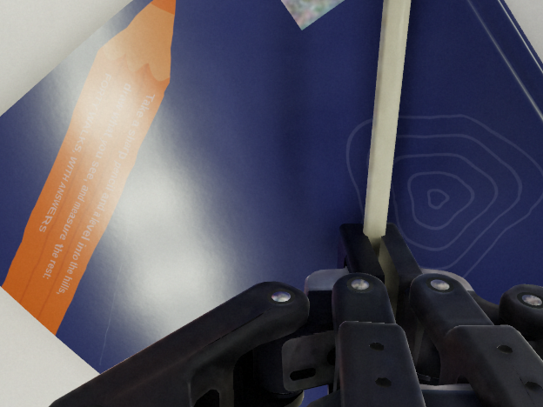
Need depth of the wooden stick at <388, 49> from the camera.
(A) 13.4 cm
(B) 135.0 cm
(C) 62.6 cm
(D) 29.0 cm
A
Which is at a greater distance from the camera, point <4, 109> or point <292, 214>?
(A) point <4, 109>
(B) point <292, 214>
A
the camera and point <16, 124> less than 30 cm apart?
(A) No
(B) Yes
B
